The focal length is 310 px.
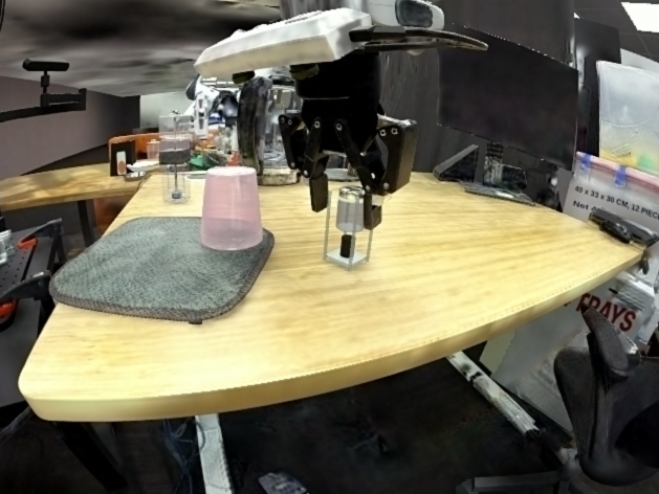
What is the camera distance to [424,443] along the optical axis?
33.12 inches

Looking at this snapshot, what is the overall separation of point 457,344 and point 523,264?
214 mm

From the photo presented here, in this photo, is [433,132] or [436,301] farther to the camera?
[433,132]

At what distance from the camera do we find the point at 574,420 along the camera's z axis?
0.415 metres

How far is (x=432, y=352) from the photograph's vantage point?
0.225m

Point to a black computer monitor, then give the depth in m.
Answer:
(495, 80), 0.701 m

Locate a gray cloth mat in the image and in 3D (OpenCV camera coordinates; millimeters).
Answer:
[158, 247], at (-195, 0, 321)

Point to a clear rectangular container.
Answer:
(172, 182)

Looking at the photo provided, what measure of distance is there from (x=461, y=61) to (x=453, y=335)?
77.3cm

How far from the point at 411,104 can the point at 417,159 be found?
14.02 inches

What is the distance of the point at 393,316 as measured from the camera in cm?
24.8

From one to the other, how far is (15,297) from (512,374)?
4.704ft

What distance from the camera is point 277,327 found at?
224 mm

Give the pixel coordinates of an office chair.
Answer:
(605,430)

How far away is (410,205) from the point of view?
1.948 feet

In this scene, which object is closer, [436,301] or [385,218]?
[436,301]

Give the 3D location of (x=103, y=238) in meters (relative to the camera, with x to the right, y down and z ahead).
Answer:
(-0.290, -0.012, 0.328)

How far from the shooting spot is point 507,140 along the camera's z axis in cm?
76.9

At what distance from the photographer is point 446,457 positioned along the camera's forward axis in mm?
782

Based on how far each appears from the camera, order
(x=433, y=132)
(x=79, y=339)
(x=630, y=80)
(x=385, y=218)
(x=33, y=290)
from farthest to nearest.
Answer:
1. (x=433, y=132)
2. (x=630, y=80)
3. (x=385, y=218)
4. (x=33, y=290)
5. (x=79, y=339)

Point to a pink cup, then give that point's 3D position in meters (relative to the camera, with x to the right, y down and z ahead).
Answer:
(223, 203), at (-0.109, -0.045, 0.309)

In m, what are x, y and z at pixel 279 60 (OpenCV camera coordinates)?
(-0.028, -0.104, 0.151)
